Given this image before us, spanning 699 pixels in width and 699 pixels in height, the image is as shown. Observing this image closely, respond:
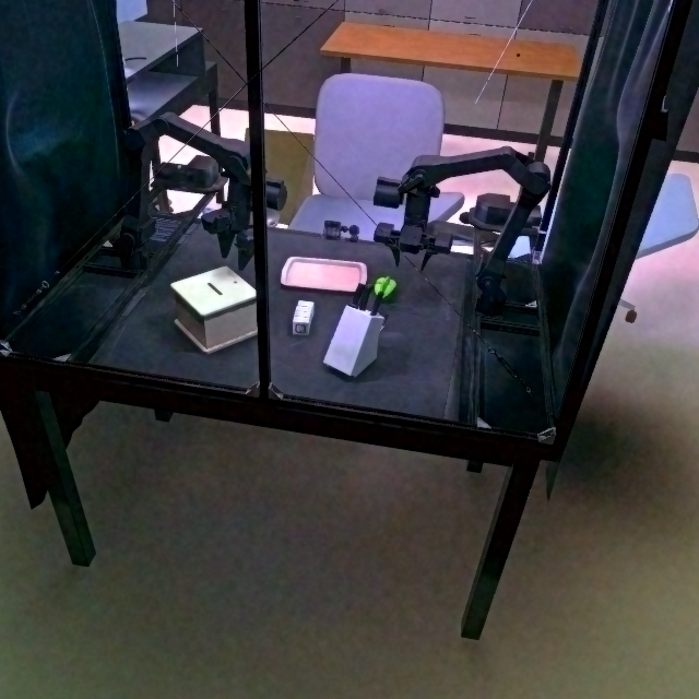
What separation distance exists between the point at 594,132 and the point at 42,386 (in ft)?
4.50

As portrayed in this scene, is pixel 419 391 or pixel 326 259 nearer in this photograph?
pixel 419 391

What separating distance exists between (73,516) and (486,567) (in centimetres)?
108.4

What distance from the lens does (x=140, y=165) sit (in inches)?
60.27

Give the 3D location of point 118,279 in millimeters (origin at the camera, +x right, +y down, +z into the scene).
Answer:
(-602, -184, 1725)

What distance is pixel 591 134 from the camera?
1.51 meters

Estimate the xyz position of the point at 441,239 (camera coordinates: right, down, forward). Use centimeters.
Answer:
(21.8, -26.0, 156.5)

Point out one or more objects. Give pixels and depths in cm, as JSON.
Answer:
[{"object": "pink tray", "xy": [328, 276], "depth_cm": 178.6}]

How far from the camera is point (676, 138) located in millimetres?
934

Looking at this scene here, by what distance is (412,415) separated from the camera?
1353 millimetres

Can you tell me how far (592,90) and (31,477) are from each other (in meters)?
1.65

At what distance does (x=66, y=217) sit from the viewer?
5.843ft

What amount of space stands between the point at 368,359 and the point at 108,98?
40.08 inches

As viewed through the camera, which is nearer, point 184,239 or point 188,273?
point 188,273

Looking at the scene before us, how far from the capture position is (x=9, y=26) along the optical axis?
135.1 cm

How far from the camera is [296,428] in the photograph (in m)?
1.44

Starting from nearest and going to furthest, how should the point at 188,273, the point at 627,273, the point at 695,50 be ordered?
1. the point at 695,50
2. the point at 627,273
3. the point at 188,273

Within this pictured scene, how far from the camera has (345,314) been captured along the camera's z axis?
4.740ft
